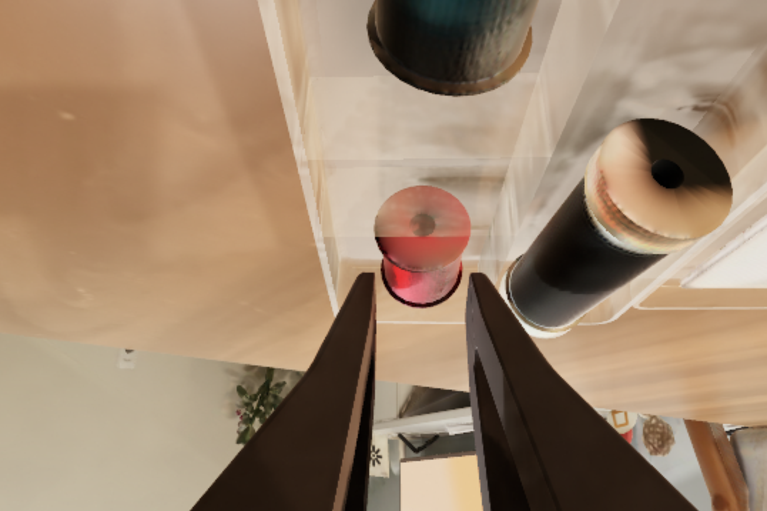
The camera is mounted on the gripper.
the spot at (86, 290) L/R of the fingertips: Left.
the spot at (151, 257) L/R of the fingertips: Left.
the spot at (270, 324) L/R of the fingertips: Left.
the spot at (86, 290) along-axis distance ahead of gripper: 0.036 m.
the spot at (151, 257) forward offset from the gripper tips along the gripper's pointing direction: 0.025 m.
forward end effector travel left to the spot at (270, 324): 0.052 m.
